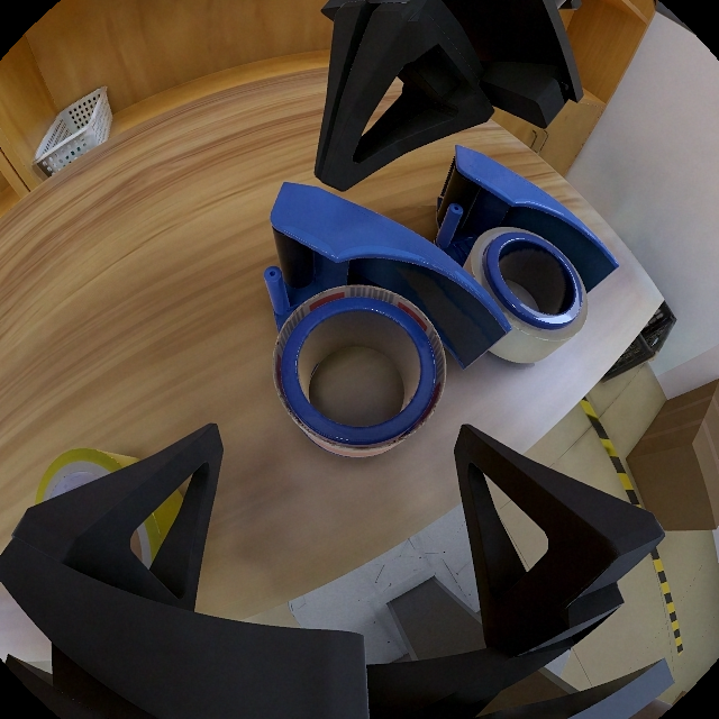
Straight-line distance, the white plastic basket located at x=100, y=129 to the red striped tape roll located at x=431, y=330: 0.642 m.
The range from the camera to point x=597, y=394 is 1.022 m.
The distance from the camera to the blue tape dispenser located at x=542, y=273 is 0.204 m.
